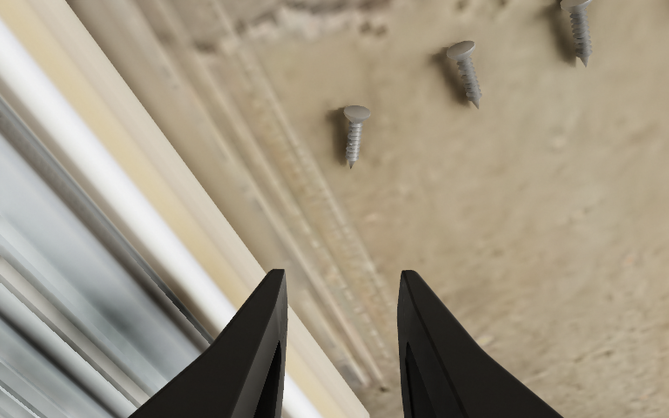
Question: Tell me the distance from the viewpoint to pixel 77,294.
Answer: 13 cm.

Question: Quick one: depth of the screw at 352,154?
Answer: 15 cm.

Question: Determine the distance from pixel 97,145 to the screw at 352,154.
Answer: 7 cm.

Question: By what amount is pixel 97,145 deeper than pixel 462,334?
Answer: 4 cm.

Question: How much distance lies between pixel 77,294 and pixel 28,394, point to point?
Answer: 4 cm.

